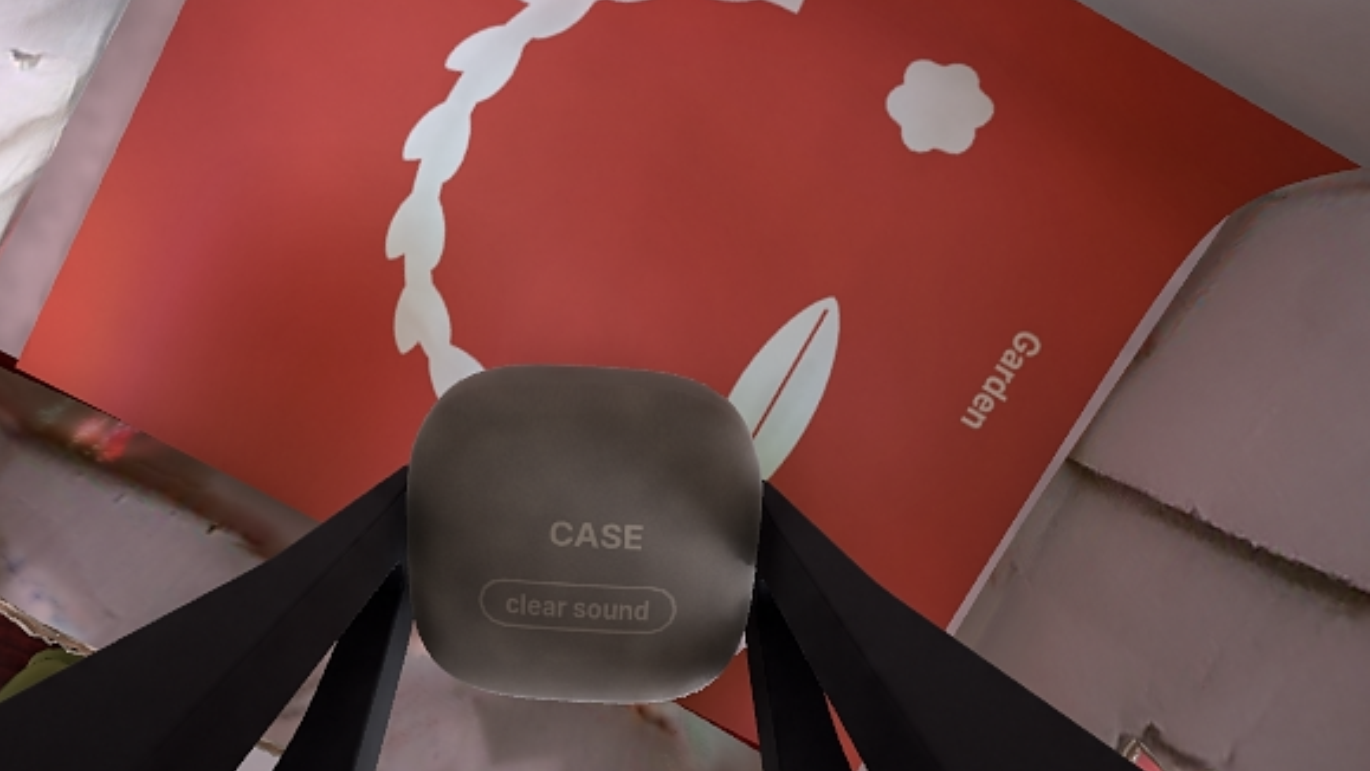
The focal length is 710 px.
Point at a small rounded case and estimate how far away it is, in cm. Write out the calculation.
Pixel: (580, 493)
Endpoints: (407, 533), (758, 533)
Apparent size = 758 - 407 = 351 px
Real size: about 4.7 cm
Depth = focal length * real size / apparent size = 710 * 4.7 / 351 = 9.5 cm
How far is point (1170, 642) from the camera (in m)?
0.148
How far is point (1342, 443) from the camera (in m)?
0.138
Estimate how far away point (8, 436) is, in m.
0.176
